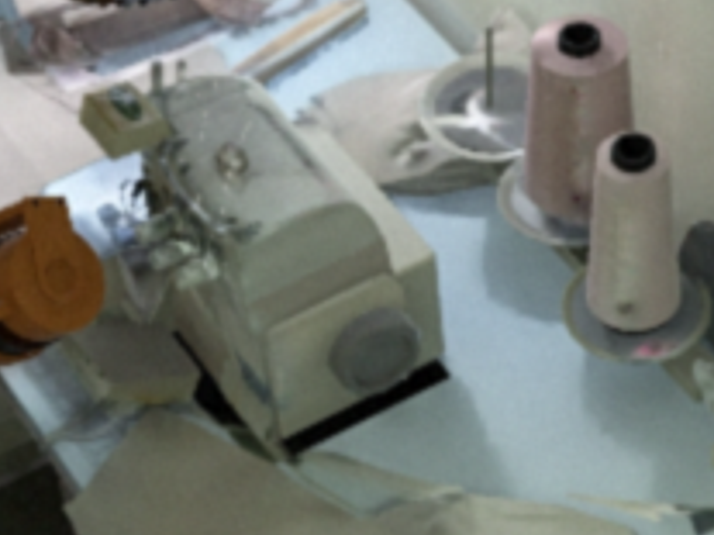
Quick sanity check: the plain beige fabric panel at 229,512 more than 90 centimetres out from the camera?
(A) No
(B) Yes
(B) Yes
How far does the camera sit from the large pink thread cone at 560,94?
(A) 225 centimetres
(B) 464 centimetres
(A) 225 centimetres
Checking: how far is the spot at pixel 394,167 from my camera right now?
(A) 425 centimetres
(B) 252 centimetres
(B) 252 centimetres
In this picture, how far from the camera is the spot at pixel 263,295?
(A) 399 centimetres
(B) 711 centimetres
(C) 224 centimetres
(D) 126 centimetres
(C) 224 centimetres
